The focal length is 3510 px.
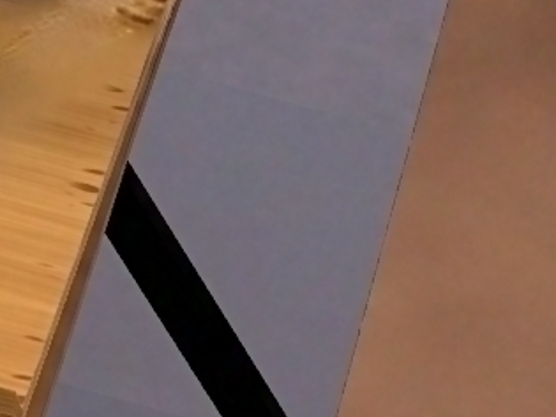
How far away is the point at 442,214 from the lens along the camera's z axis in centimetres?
130.0

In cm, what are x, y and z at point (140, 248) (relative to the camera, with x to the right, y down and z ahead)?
(-7.8, 2.2, 198.0)

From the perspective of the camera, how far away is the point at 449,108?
1340 mm

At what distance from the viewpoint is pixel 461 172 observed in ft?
4.322

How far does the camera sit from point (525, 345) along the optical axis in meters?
1.261

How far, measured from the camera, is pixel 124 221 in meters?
1.968

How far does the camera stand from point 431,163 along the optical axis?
131.8 centimetres

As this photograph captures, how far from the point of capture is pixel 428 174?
4.310ft

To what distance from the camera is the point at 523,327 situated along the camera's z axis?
126.7cm

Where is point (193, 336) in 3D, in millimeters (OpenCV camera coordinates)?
(-49, 74, 2021)

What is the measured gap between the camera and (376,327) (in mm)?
1255

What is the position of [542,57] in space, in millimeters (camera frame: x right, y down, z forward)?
(103, -59, 1369)
